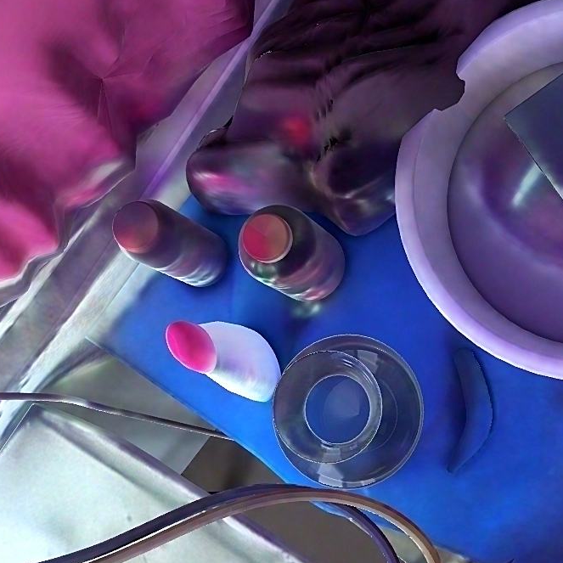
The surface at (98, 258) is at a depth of 5 ft.
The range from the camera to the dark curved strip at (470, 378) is 5 ft.
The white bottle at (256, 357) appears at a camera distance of 5 ft.
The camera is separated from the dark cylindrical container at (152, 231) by 4 ft.
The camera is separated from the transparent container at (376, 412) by 4 ft.
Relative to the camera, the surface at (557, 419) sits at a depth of 5 ft.
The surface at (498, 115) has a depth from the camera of 5 ft.
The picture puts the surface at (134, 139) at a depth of 5 ft.
